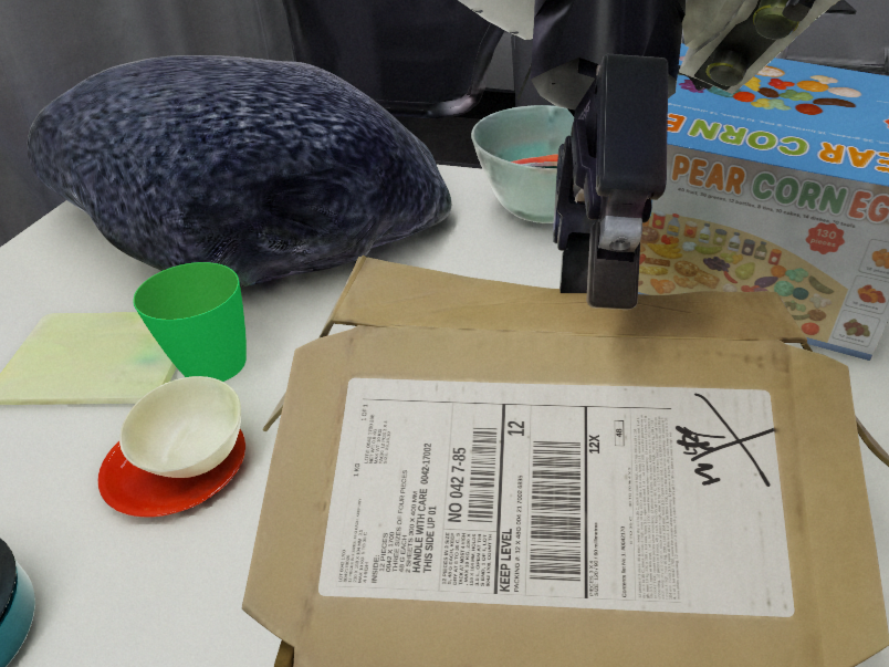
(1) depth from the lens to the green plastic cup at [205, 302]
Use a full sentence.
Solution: The distance between the lens and the green plastic cup at [205, 302] is 23 inches.
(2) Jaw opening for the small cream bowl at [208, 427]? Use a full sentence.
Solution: The real-world width of the small cream bowl at [208, 427] is close to 3 inches.
